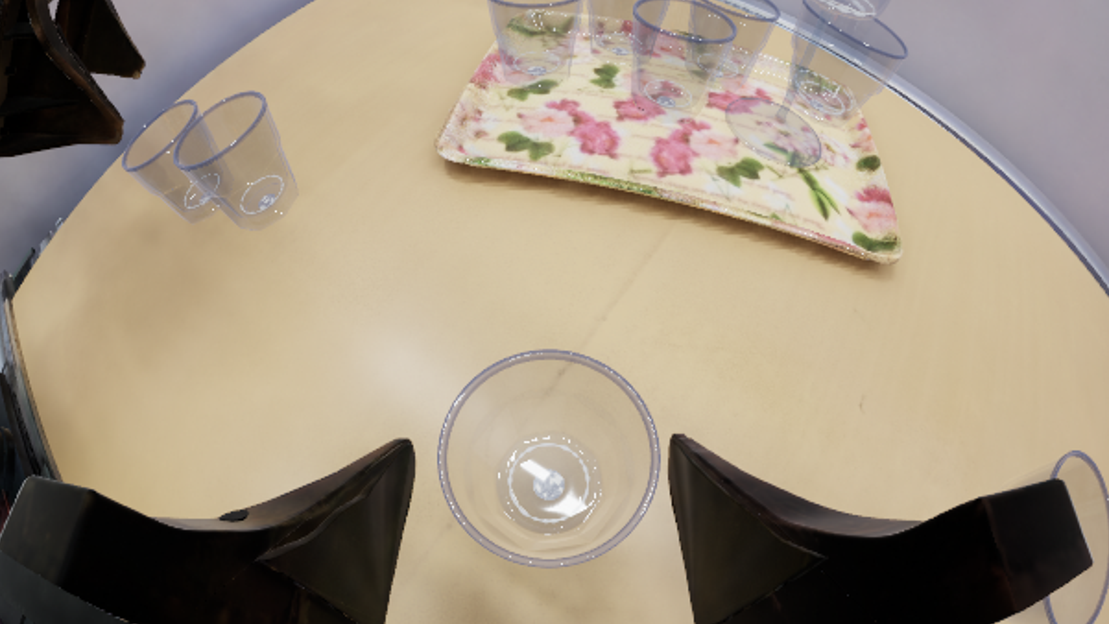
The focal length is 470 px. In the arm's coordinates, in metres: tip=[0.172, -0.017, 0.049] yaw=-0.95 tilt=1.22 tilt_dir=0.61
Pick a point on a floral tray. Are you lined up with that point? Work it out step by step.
Floral tray: pixel (584, 126)
Spot straight below the gripper: (542, 461)
Offset right in the picture: about 0.025 m
Offset up in the picture: about 0.208 m
Picture right, in the arm's axes = (cos(yaw), sin(yaw)) = (cos(-0.95), sin(-0.95)) = (0.582, -0.813)
Picture up, in the arm's axes = (-sin(yaw), cos(yaw)) = (0.813, 0.582)
Move = offset right * picture right + offset up * picture up = 0.025 * (0.582, -0.813) + 0.208 * (0.813, 0.582) = (0.184, 0.101) m
Target = tip + move = (0.172, -0.017) + (0.184, 0.101) = (0.356, 0.084) m
Length of the move = sqrt(0.184^2 + 0.101^2) = 0.210 m
Lined up (within 0.02 m)? 0.210 >= 0.02, so no
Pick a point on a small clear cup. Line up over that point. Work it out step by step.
Small clear cup: pixel (534, 54)
Spot straight below the gripper: (542, 461)
Offset right in the picture: about -0.007 m
Offset up in the picture: about 0.247 m
Picture right, in the arm's axes = (cos(yaw), sin(yaw)) = (cos(-0.95), sin(-0.95)) = (0.582, -0.813)
Picture up, in the arm's axes = (-sin(yaw), cos(yaw)) = (0.813, 0.582)
Move = offset right * picture right + offset up * picture up = -0.007 * (0.582, -0.813) + 0.247 * (0.813, 0.582) = (0.197, 0.149) m
Target = tip + move = (0.172, -0.017) + (0.197, 0.149) = (0.369, 0.132) m
Length of the move = sqrt(0.197^2 + 0.149^2) = 0.247 m
Lined up already (within 0.02 m)? 0.247 >= 0.02, so no
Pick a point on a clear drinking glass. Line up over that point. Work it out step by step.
Clear drinking glass: pixel (702, 41)
Spot straight below the gripper: (542, 461)
Offset right in the picture: about 0.086 m
Offset up in the picture: about 0.206 m
Picture right, in the arm's axes = (cos(yaw), sin(yaw)) = (cos(-0.95), sin(-0.95)) = (0.582, -0.813)
Picture up, in the arm's axes = (-sin(yaw), cos(yaw)) = (0.813, 0.582)
Move = offset right * picture right + offset up * picture up = 0.086 * (0.582, -0.813) + 0.206 * (0.813, 0.582) = (0.218, 0.050) m
Target = tip + move = (0.172, -0.017) + (0.218, 0.050) = (0.390, 0.033) m
Length of the move = sqrt(0.218^2 + 0.050^2) = 0.224 m
Lined up already (within 0.02 m)? 0.224 >= 0.02, so no
